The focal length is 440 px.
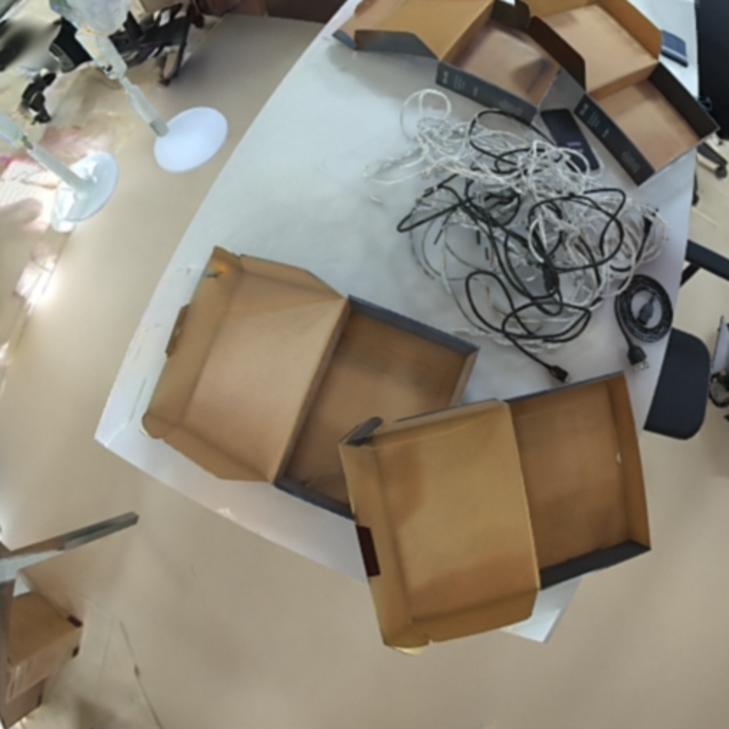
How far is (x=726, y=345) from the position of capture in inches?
53.28

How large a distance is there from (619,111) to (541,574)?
106.1 centimetres

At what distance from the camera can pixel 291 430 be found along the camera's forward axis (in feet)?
2.305

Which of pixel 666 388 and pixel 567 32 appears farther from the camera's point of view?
pixel 666 388

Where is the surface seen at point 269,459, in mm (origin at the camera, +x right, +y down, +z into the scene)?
(-156, 155, 705)

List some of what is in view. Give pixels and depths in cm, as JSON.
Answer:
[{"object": "black power cable", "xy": [629, 317], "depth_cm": 77.5}, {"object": "open cardboard box", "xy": [272, 325], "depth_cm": 76.2}]

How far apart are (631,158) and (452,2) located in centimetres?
59.7

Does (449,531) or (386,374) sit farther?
(386,374)

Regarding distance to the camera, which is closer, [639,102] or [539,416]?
[539,416]

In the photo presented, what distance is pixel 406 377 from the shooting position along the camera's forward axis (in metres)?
0.783

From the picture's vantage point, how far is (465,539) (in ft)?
2.191

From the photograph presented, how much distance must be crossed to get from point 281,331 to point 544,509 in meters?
0.575

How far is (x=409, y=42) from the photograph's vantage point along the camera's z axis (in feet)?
2.534

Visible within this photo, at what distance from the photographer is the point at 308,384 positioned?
0.710 meters

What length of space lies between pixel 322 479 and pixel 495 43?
108.8cm

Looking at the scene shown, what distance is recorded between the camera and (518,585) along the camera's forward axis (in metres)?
0.657

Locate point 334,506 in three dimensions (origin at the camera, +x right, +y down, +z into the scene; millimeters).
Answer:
(-50, 232, 697)

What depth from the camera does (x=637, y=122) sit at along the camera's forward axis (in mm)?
833
